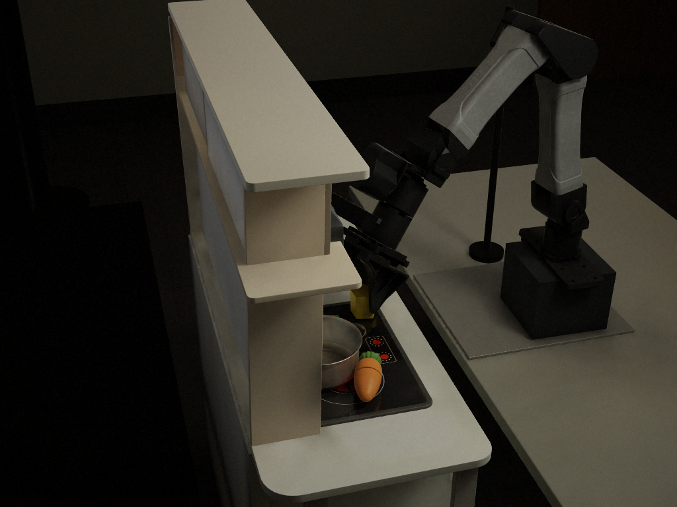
[INFO] camera-to-spot at (77, 337) distance: 2.31 meters
[INFO] the toy carrot at pixel (369, 376) depth estimate: 1.21 meters
[INFO] more distant of the spot at (494, 485) / the spot at (588, 320): the spot at (494, 485)
[INFO] farther-by the spot at (112, 234) vs the spot at (67, 364): 0.58 meters
[INFO] the spot at (331, 455) distance to camera: 1.13 meters
[INFO] the spot at (502, 302) range from camera: 1.66 meters
